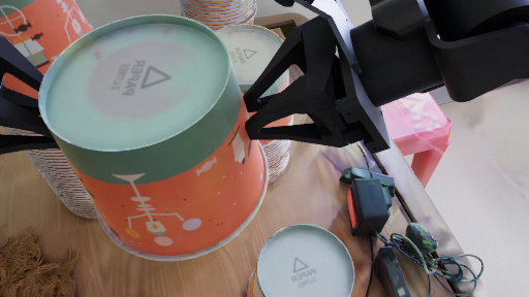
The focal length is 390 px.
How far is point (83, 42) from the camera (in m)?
0.295
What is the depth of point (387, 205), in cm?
65.8
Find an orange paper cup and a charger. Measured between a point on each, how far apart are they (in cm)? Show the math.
Orange paper cup: pixel (138, 169), depth ≈ 24.3 cm
Charger: pixel (364, 211), depth ≈ 65.0 cm
Gap in the image plane ≈ 25.8 cm
Depth gap = 65.0 − 24.3 = 40.7 cm
Total distance = √(gap in the image plane² + depth gap²) = √(25.8² + 40.7²) = 48.2 cm
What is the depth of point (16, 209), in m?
0.711
